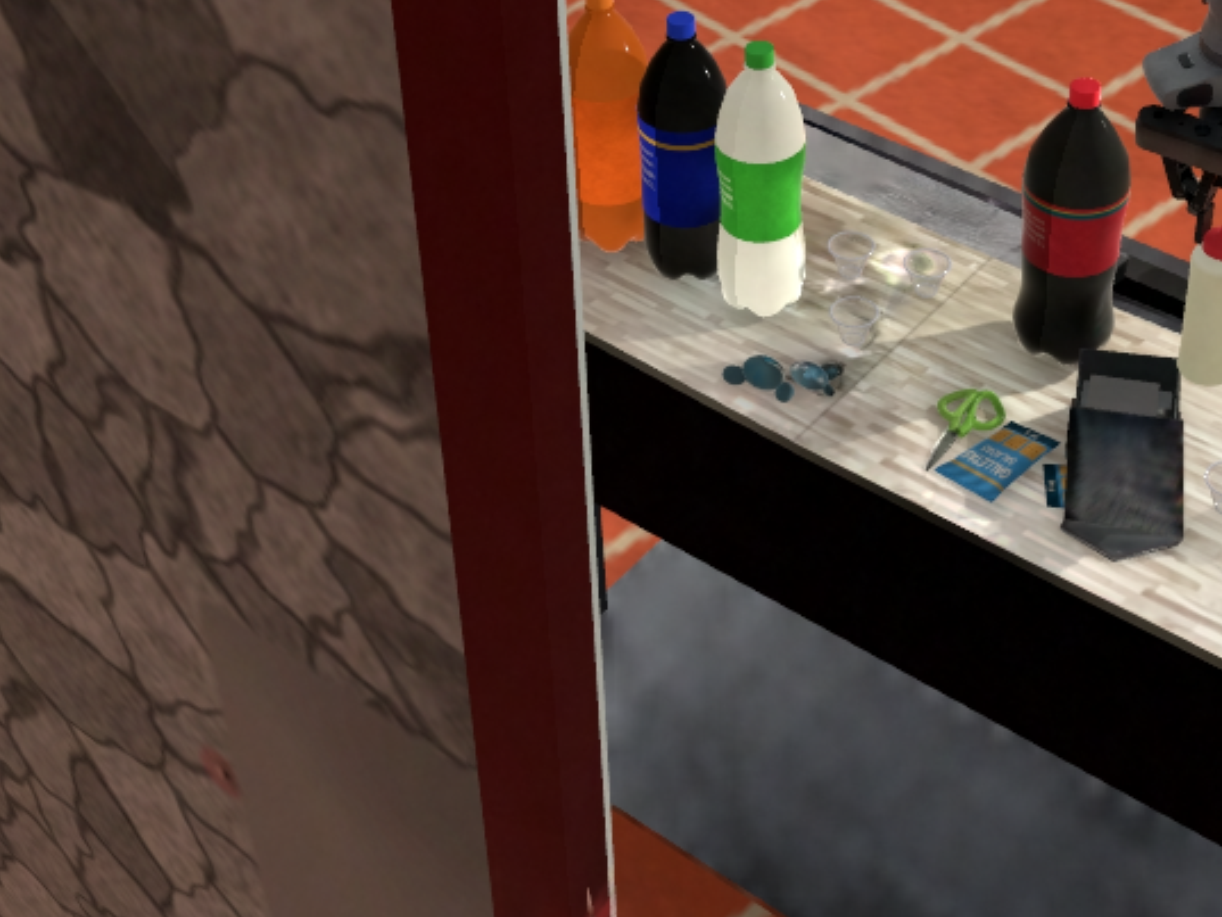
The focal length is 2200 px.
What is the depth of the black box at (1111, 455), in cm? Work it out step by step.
Real size ≈ 11.1 cm
Opposite edges: (1065, 453), (1183, 459)
Apparent size = √((1183 − 1065)² + (459 − 453)²) = 118 px
Depth = focal length × real size / apparent size = 2200 × 11.1 / 118 = 206.9 cm
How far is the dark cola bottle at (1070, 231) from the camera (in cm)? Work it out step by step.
Real size ≈ 9.9 cm
Opposite edges: (1021, 228), (1121, 235)
Apparent size = √((1121 − 1021)² + (235 − 228)²) = 100 px
Depth = focal length × real size / apparent size = 2200 × 9.9 / 100 = 217.8 cm
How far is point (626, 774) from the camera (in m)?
3.04
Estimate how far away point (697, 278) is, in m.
2.48
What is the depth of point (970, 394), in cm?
230.3
